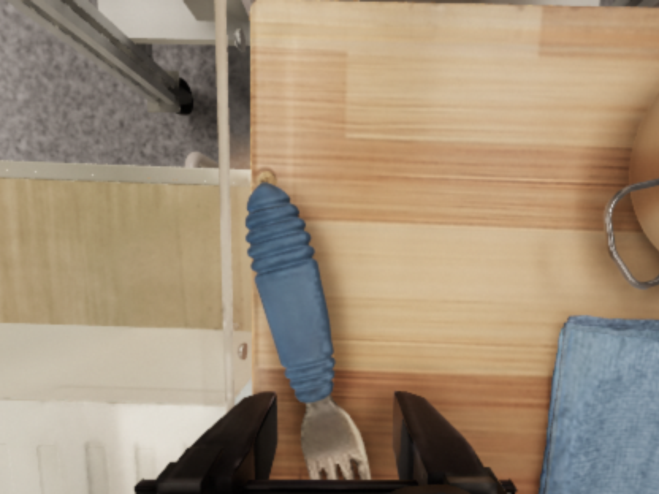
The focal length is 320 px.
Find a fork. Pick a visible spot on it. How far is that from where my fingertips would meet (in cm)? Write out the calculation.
Where the fingertips would meet: pixel (335, 418), depth ~ 12.4 cm
Fork: pixel (292, 336), depth ~ 11.6 cm
Ahead = object depth - fingertip depth = 11.6 - 12.4 = -0.8 cm
Right of the fingertips ~ -1.5 cm
Down from the fingertips ~ -3.2 cm
Total distance = sqrt(ahead**2 + right**2 + down**2) = sqrt((-0.8)**2 + (-1.5)**2 + (-3.2)**2) = 3.6 cm
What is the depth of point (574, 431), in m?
0.130
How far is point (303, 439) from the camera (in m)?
0.132
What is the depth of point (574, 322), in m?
0.128
